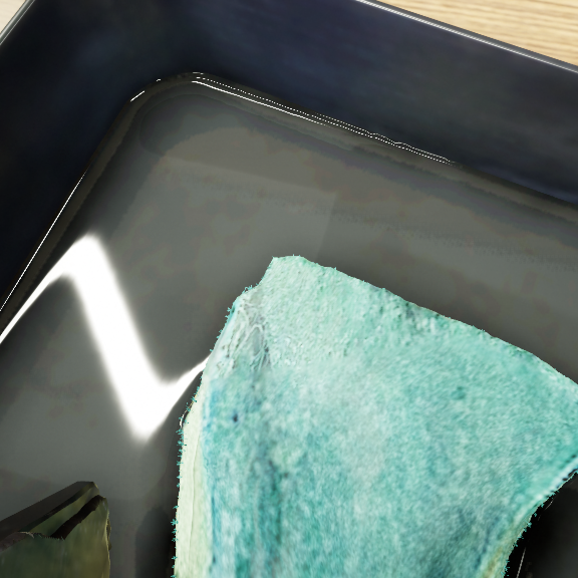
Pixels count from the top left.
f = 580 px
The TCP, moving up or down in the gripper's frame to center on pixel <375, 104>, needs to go 6.1 cm up.
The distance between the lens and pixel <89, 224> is 12.8 cm.
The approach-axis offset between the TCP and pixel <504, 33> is 10.3 cm.
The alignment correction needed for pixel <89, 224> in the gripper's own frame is 6.5 cm left and 3.6 cm up.
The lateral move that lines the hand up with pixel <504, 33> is 3.3 cm right.
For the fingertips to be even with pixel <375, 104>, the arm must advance 5.9 cm.
